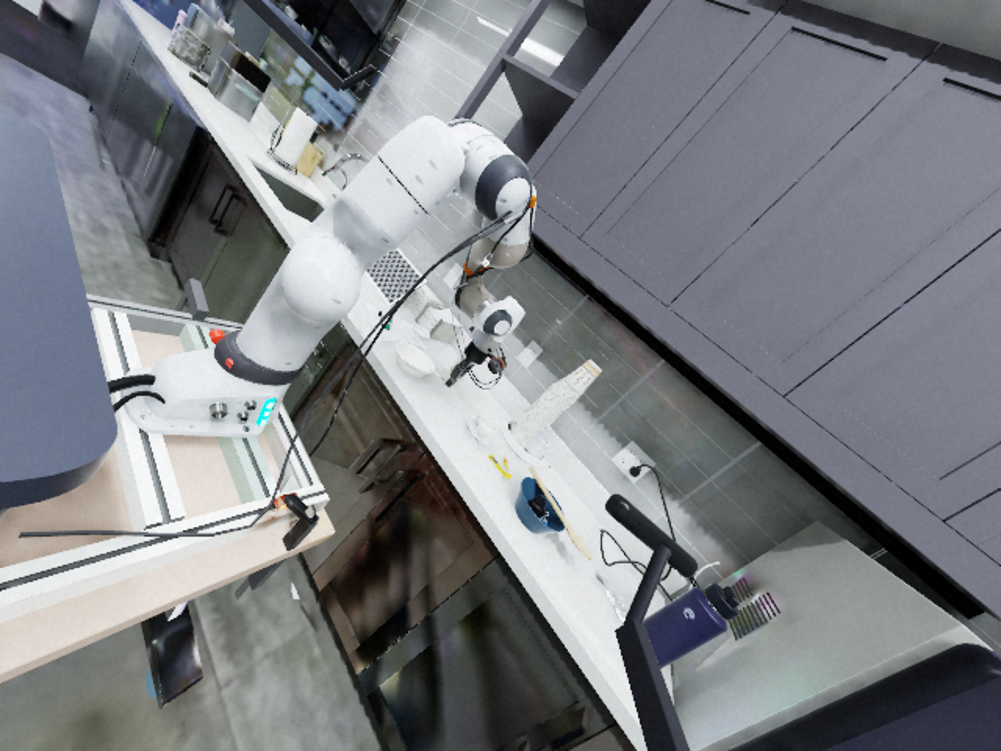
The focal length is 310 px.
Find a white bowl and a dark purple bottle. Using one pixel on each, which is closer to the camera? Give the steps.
White bowl: pixel (415, 357), depth ≈ 112.6 cm
Dark purple bottle: pixel (695, 625), depth ≈ 69.6 cm
Depths: 69.6 < 112.6
Closer to the camera: dark purple bottle
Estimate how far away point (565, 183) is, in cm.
108.9
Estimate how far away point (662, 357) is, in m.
1.177
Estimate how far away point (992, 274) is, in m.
0.659
